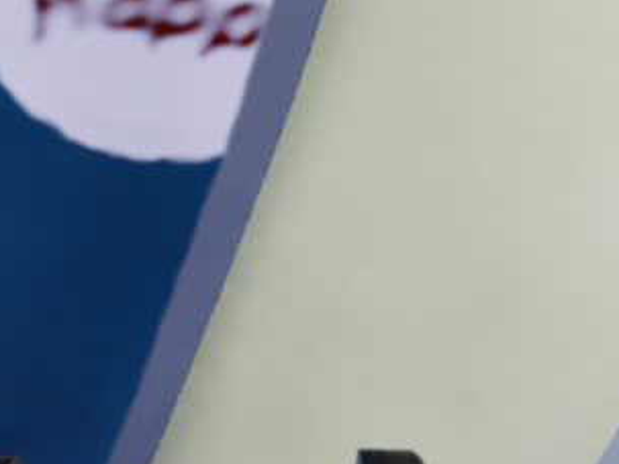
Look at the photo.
- Distance of point [344, 9] from camera < 30 cm? Yes or no?
- Yes
- camera to point [613, 97] distance pls
(Unit: centimeters) Tell me briefly.
- The camera is 15.9 cm from point [613, 97].
- Which is nearer in depth, point [450, 338] or point [197, 189]? Tell me briefly.
- I'd say point [197, 189].
- Tell me how far into the scene point [70, 150] sits, measured from the camera. (Unit: centimeters) Tell me briefly.
- The depth is 13.8 cm.
- i need the depth for point [575, 5]
(Unit: centimeters) Tell me briefly.
- Estimated at 14.9 cm.
- Quick one: depth of point [342, 123]? (Unit: centimeters) Tell me briefly.
- Approximately 15.1 cm.
